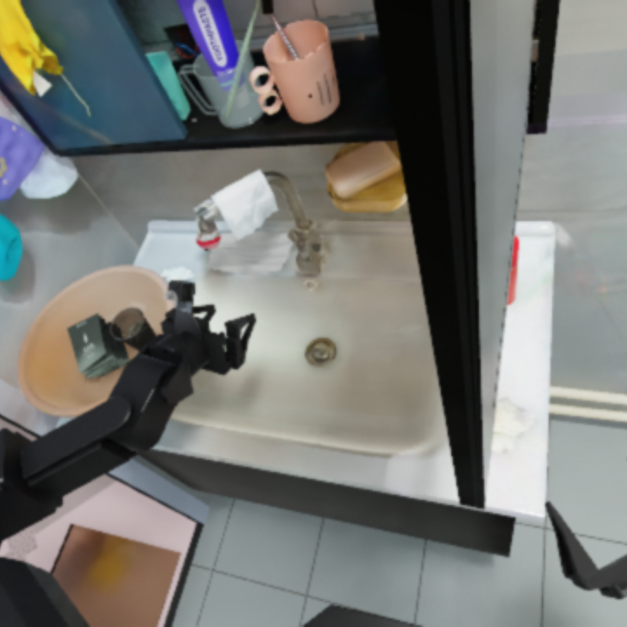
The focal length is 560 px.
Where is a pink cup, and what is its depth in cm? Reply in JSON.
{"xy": [298, 84], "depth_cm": 70.0}
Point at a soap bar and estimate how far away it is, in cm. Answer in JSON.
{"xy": [368, 164], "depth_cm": 84.1}
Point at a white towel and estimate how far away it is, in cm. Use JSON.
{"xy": [251, 209], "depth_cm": 87.7}
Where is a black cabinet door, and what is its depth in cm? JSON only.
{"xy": [438, 122], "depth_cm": 13.2}
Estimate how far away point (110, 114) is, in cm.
80.5
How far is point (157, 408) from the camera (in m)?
0.683
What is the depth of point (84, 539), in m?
1.780
